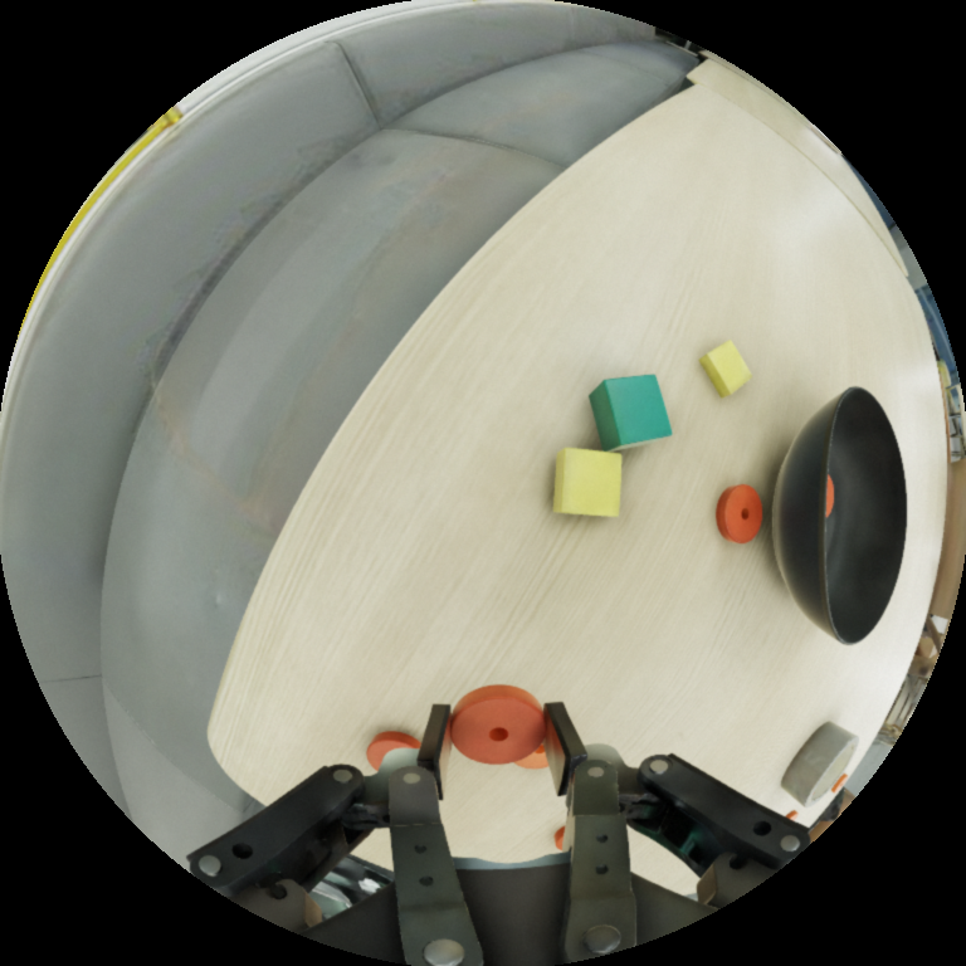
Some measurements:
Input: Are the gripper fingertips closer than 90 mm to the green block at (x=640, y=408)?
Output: no
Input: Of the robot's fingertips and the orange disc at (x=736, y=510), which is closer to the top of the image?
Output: the orange disc at (x=736, y=510)
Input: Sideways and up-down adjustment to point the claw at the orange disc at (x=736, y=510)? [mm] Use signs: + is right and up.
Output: [147, 81]
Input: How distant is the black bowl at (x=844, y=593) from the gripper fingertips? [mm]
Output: 286
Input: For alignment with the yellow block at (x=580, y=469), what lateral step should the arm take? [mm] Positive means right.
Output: 41
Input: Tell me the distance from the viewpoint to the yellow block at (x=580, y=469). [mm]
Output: 156
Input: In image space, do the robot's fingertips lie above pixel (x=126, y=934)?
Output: yes
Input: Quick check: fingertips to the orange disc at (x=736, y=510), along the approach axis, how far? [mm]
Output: 47
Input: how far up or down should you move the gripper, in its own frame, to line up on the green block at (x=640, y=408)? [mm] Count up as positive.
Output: 133
